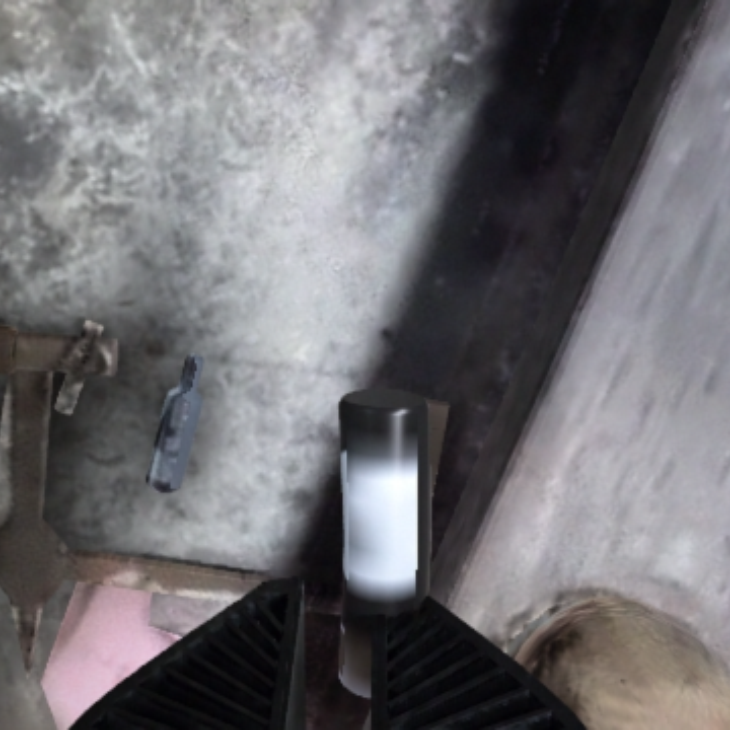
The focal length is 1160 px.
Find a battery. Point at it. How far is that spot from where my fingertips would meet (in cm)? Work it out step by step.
Where the fingertips would meet: at (381, 656), depth ≈ 15.8 cm
Battery: at (396, 473), depth ≈ 14.1 cm
Ahead = object depth - fingertip depth = 14.1 - 15.8 = -1.7 cm
Right of the fingertips ≈ 0.2 cm
Down from the fingertips ≈ -2.7 cm
Total distance = √(ahead² + right² + down²) = √((-1.7)² + 0.2² + (-2.7)²) = 3.2 cm
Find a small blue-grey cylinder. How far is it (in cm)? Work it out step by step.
Pixel: (179, 418)
Edge pixels: (160, 492), (196, 355)
Apparent size = √((196 - 160)² + (492 - 355)²) = 142 px
Physical size ≈ 3.9 cm
Depth = focal length · physical size / apparent size = 1160 · 3.9 / 142 = 31.9 cm
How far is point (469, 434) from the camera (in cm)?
32.1
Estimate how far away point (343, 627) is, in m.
0.150
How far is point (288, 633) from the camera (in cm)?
14.2
